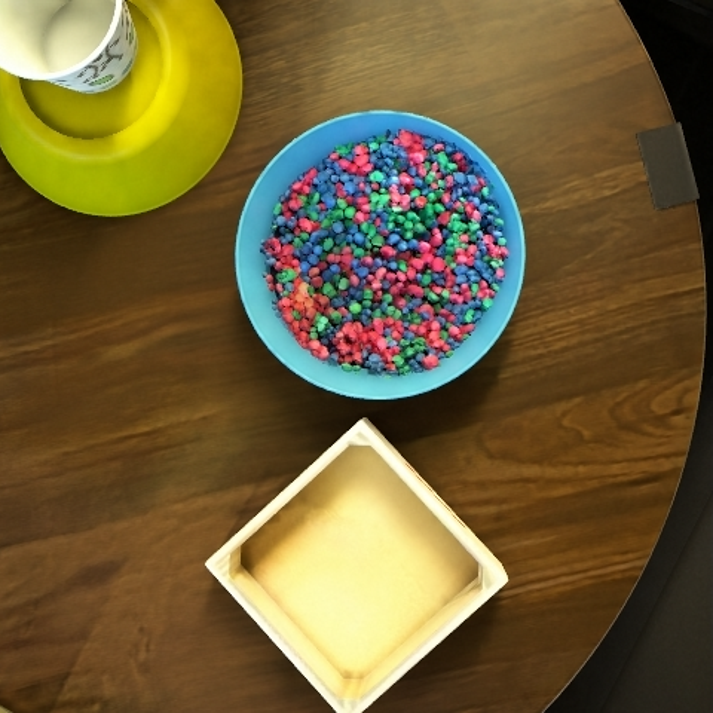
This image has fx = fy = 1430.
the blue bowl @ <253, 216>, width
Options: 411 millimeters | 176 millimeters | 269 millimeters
176 millimeters

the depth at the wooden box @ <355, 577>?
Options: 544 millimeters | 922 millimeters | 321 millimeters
922 millimeters

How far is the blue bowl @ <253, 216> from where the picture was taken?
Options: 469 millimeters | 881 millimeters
881 millimeters

